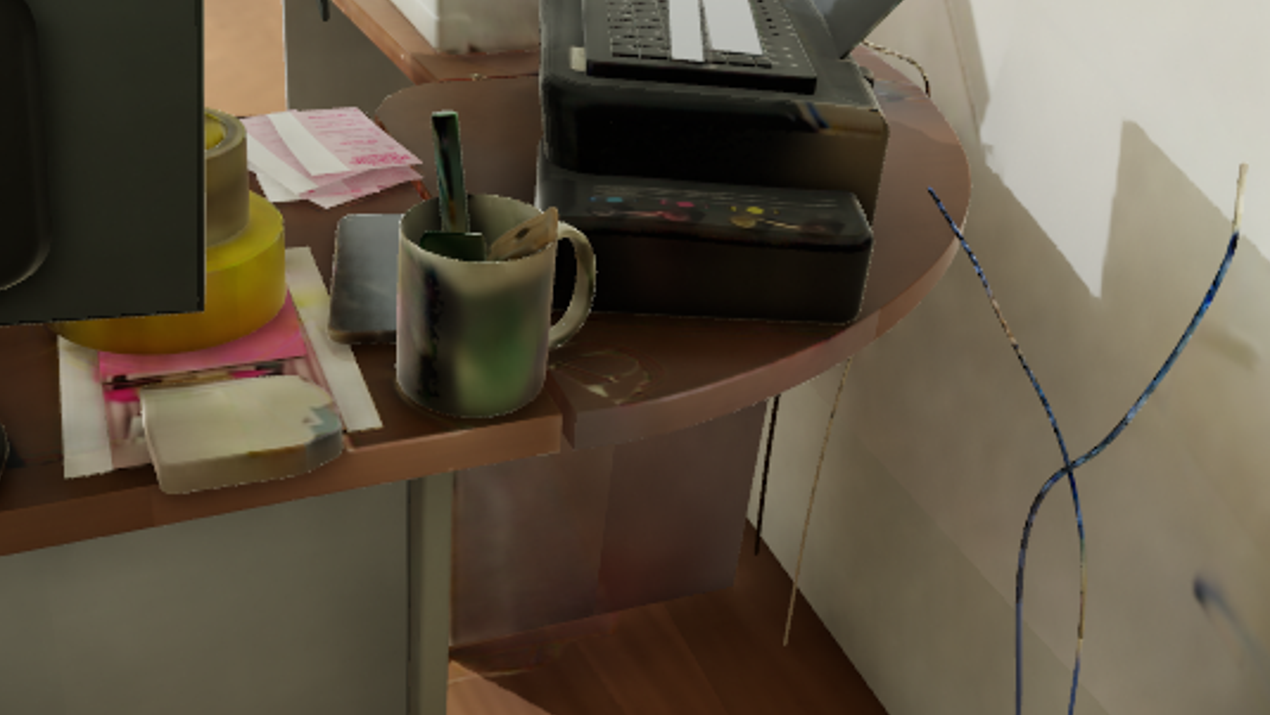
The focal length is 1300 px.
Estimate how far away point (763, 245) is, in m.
0.770
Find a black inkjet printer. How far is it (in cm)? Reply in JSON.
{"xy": [625, 174], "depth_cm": 81.6}
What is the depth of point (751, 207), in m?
0.795
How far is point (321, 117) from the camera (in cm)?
100.9
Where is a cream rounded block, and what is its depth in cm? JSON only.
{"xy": [300, 424], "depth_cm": 63.0}
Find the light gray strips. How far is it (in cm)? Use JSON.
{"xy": [689, 43], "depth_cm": 84.3}
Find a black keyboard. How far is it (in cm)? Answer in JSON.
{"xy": [616, 5], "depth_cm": 91.2}
